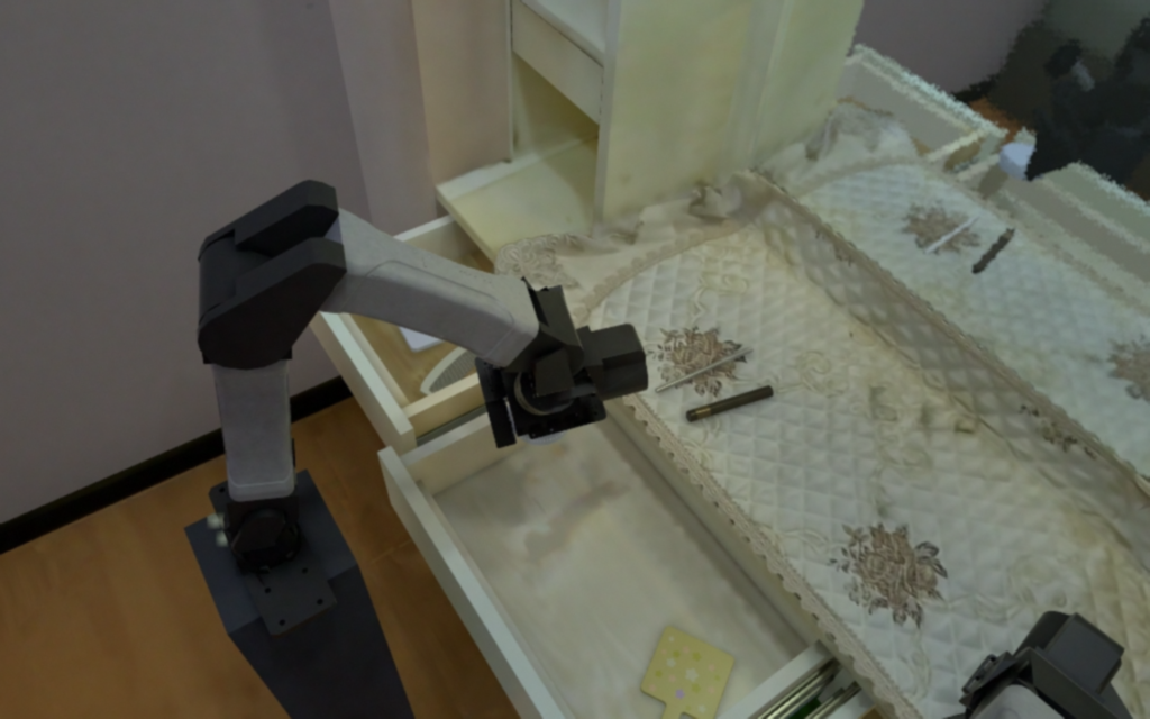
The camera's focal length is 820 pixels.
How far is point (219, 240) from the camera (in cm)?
60.4
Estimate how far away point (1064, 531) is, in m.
0.92
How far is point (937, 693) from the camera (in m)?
0.80
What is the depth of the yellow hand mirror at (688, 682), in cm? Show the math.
Real size ≈ 8.7 cm
Edge pixels: (649, 665), (721, 696)
Size in pixels = √((721 − 649)² + (696 − 665)²) = 78 px
Distance = focal length × real size ÷ size in pixels = 820 × 8.7 ÷ 78 = 91.5 cm
